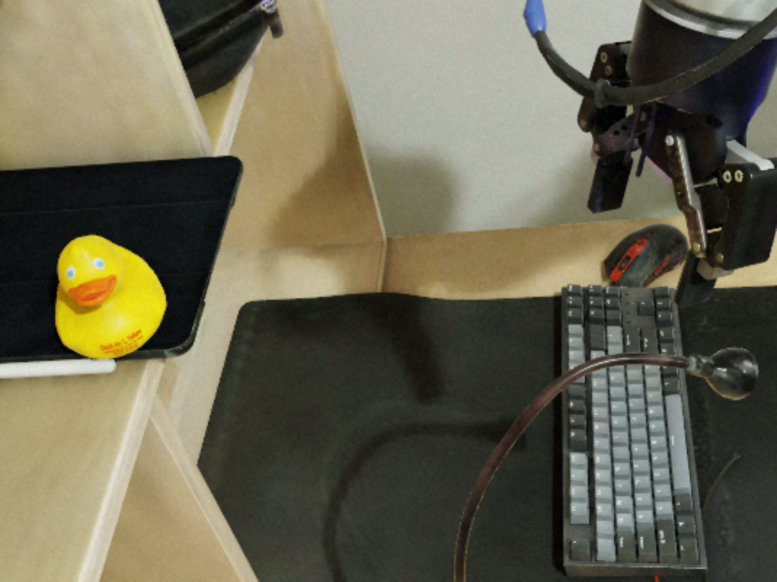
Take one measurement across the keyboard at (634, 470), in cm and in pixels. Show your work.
Physical size ≈ 13.1 cm
Endpoints: (563, 471), (695, 470)
Size in pixels = sqrt((695 - 563)^2 + (471 - 470)^2) = 132 px
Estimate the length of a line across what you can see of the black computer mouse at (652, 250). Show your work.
Physical size ≈ 11.2 cm
Endpoints: (606, 279), (682, 232)
Size in pixels = sqrt((682 - 606)^2 + (279 - 232)^2) = 89 px
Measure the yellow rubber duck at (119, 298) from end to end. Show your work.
Physical size ≈ 6.4 cm
Endpoints: (57, 294), (165, 301)
Size in pixels = sqrt((165 - 57)^2 + (301 - 294)^2) = 108 px
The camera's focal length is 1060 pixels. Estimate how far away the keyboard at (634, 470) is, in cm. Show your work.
Depth = focal length * physical size / size in pixels = 1060 * 13.1 / 132 = 105.2 cm
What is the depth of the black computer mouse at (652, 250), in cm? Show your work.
Depth = focal length * physical size / size in pixels = 1060 * 11.2 / 89 = 133.4 cm
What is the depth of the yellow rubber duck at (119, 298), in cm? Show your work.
Depth = focal length * physical size / size in pixels = 1060 * 6.4 / 108 = 62.8 cm
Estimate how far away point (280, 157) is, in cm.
126.7
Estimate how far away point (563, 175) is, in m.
1.75
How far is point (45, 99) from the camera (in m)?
0.71
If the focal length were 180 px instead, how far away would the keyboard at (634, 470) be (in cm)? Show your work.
Depth = focal length * physical size / size in pixels = 180 * 13.1 / 132 = 17.9 cm
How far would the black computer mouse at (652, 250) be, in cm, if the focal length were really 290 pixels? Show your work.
Depth = focal length * physical size / size in pixels = 290 * 11.2 / 89 = 36.5 cm
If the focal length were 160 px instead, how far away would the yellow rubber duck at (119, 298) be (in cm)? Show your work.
Depth = focal length * physical size / size in pixels = 160 * 6.4 / 108 = 9.5 cm
